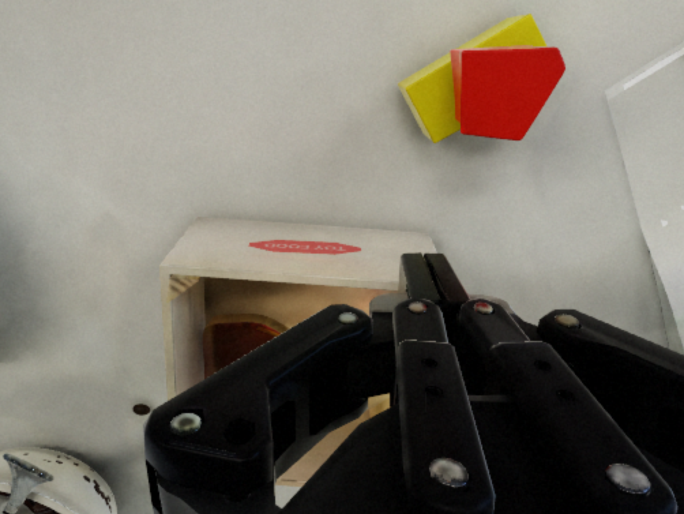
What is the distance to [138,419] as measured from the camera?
1.088 ft

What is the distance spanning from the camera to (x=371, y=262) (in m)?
0.232

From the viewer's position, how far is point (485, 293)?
0.291m

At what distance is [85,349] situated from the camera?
30.7 cm

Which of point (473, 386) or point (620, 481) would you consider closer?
point (620, 481)

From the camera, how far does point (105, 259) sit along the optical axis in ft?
0.918

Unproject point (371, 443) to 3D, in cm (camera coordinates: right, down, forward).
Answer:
(0.5, 3.2, 8.5)

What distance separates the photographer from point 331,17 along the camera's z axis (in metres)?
0.226

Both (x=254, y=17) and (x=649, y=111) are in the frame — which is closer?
(x=254, y=17)

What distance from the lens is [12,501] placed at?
0.280 m

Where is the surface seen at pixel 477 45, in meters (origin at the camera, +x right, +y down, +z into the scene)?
(0.058, -0.091, 0.206)

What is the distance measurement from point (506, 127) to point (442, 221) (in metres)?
0.093

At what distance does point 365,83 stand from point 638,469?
0.206 m

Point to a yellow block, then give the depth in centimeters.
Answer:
(432, 89), 21.3 centimeters

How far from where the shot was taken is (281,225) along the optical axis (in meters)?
0.265

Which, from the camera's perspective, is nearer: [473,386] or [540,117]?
[473,386]

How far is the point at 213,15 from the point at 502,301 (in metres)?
0.188

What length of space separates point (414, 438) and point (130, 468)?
13.58 inches
